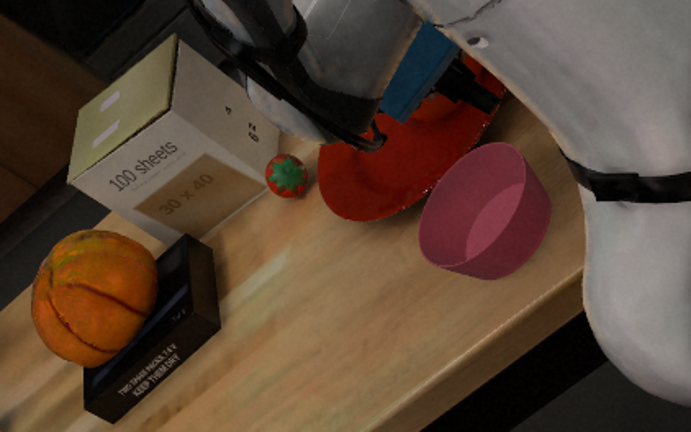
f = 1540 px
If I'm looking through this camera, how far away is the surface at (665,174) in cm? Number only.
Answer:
66
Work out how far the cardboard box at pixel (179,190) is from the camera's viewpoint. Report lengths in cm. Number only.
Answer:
163
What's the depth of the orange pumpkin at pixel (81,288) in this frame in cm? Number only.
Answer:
154
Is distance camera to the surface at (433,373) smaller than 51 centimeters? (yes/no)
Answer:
No.
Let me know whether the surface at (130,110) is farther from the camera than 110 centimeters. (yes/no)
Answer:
Yes.
